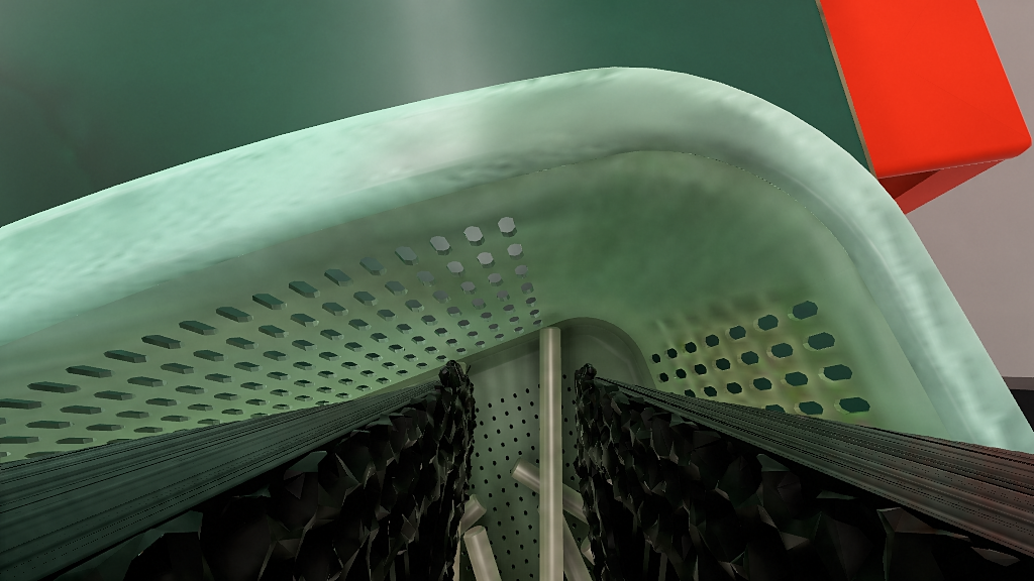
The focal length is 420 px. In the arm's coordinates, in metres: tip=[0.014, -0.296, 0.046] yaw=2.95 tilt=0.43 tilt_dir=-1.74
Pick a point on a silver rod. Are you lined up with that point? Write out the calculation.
Silver rod: pixel (554, 491)
Spot straight below the gripper: (522, 391)
Error right in the picture ≈ 0.008 m
Error up in the picture ≈ -0.024 m
Picture right, in the arm's axes = (cos(yaw), sin(yaw)) = (cos(2.95), sin(2.95)) = (-0.982, 0.190)
Picture up, in the arm's axes = (-sin(yaw), cos(yaw)) = (-0.190, -0.982)
Move = error right * picture right + error up * picture up = 0.008 * (-0.982, 0.190) + (-0.024) * (-0.190, -0.982) = (-0.003, 0.025) m
Goal = tip + move = (0.014, -0.296) + (-0.003, 0.025) = (0.011, -0.271) m
Distance to move = sqrt((-0.003)^2 + 0.025^2) = 0.025 m
Lined up (within 0.02 m)? 0.025 >= 0.02, so no
